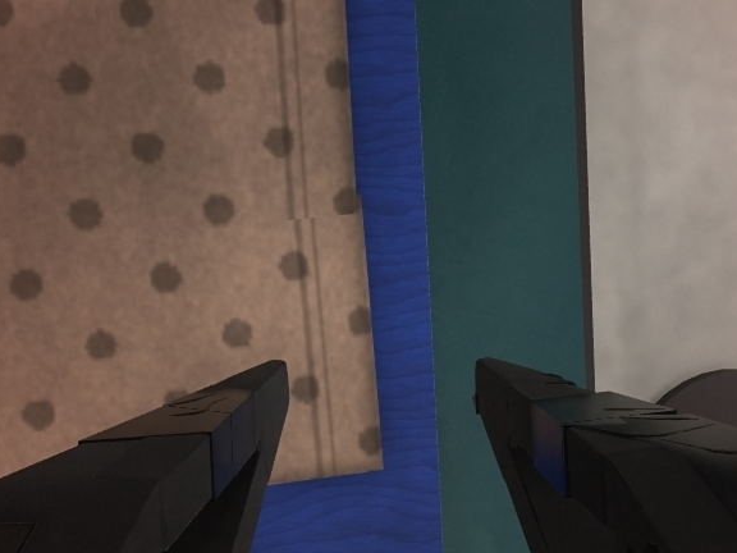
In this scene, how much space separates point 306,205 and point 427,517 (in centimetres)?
10.3

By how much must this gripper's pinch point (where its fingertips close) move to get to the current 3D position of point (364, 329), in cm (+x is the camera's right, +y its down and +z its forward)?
(-0.6, -0.6, 5.0)

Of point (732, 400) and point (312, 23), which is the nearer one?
point (312, 23)

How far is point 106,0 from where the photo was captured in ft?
0.654

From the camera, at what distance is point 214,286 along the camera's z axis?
0.210 metres

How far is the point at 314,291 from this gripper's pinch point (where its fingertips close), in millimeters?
54

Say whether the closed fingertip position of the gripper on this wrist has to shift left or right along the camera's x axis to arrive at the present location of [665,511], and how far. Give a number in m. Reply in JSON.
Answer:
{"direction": "right", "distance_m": 0.031}

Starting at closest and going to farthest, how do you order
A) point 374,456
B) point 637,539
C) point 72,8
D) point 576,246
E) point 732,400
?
point 637,539 → point 72,8 → point 374,456 → point 576,246 → point 732,400

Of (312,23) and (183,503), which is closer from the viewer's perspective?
(183,503)

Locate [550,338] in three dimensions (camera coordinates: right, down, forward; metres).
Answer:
(0.081, 0.028, 0.327)

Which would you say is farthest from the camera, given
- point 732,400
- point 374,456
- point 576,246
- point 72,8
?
point 732,400

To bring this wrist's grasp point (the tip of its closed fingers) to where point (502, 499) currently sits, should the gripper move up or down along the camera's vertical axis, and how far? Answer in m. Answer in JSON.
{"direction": "down", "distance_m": 0.078}

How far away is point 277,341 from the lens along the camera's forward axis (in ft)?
0.701

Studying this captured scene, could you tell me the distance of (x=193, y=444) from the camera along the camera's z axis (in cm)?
11.1

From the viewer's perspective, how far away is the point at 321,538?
22.5 centimetres

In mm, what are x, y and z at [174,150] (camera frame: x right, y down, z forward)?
(-53, -35, 205)

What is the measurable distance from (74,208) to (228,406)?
0.100 meters

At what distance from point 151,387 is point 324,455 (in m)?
0.053

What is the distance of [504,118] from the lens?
0.315 meters

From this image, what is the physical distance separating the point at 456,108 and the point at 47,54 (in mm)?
167

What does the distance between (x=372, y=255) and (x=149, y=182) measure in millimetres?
66

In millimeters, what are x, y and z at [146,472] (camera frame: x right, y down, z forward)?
(-30, 26, 100)

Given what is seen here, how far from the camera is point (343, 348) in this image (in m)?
0.216

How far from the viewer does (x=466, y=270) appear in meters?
0.319

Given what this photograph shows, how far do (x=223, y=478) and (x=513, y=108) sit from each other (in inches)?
9.25

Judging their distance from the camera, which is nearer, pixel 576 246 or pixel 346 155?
pixel 346 155

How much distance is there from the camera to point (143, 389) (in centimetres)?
21.0
